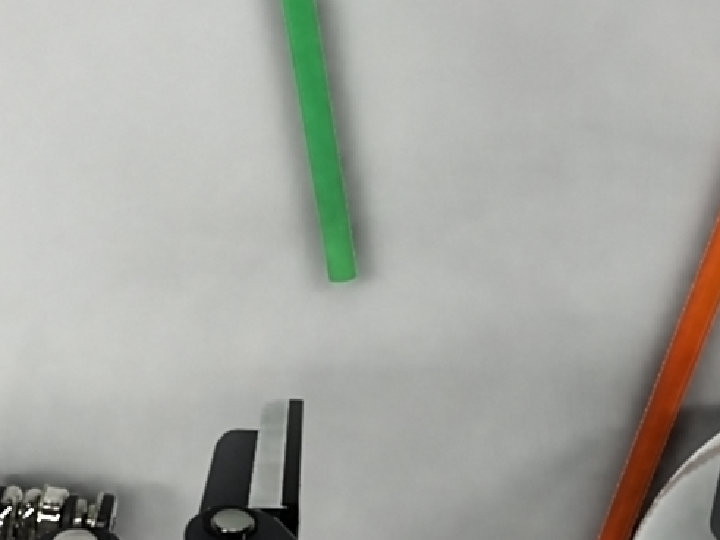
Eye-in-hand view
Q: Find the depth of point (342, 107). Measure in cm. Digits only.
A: 25
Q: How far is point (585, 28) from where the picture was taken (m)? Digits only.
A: 0.24
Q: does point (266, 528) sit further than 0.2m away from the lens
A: no
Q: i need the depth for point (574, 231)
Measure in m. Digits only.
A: 0.26
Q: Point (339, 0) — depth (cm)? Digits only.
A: 24
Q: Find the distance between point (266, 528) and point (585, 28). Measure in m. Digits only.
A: 0.17
